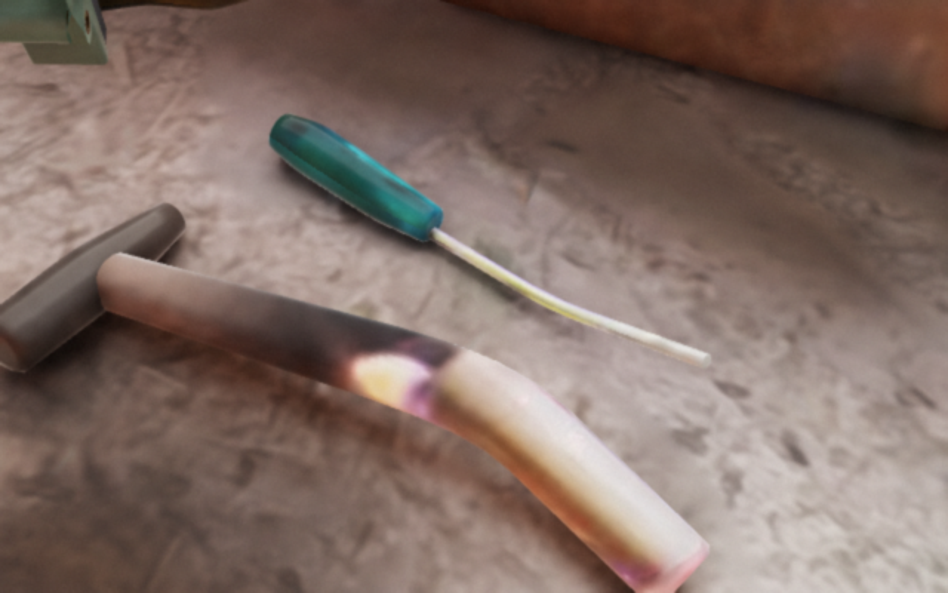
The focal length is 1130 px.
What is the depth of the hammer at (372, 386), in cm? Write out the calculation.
Actual size ≈ 24.3 cm
Opposite edges: (44, 270), (647, 484)
Size in the image = √((647 − 44)² + (484 − 270)²) = 640 px
Depth = focal length × actual size ÷ size in the image = 1130 × 24.3 ÷ 640 = 42.9 cm
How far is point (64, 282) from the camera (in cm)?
43.6
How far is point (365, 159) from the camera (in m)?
0.496
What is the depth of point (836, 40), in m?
0.538
